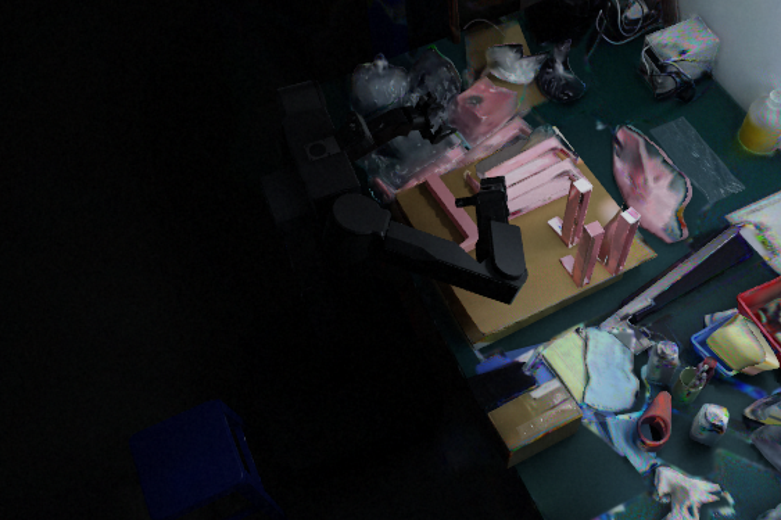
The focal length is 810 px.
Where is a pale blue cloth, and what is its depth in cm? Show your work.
Position in the image: (605, 393)
Endpoints: (607, 331), (612, 411)
Span in the image = sqrt((612 - 607)^2 + (411 - 331)^2) = 80 px
Actual span ≈ 23.2 cm
Depth = focal length * actual span / span in the image = 810 * 23.2 / 80 = 234.9 cm
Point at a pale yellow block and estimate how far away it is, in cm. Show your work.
Position in the image: (738, 330)
Endpoints: (722, 326), (766, 370)
Span in the image = sqrt((766 - 722)^2 + (370 - 326)^2) = 62 px
Actual span ≈ 16.2 cm
Depth = focal length * actual span / span in the image = 810 * 16.2 / 62 = 211.6 cm
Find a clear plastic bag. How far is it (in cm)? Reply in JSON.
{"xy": [692, 151], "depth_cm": 261.5}
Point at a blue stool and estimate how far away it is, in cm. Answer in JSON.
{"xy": [183, 456], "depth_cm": 248.8}
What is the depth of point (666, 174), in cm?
250.1
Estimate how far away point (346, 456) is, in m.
2.733
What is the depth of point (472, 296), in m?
2.279
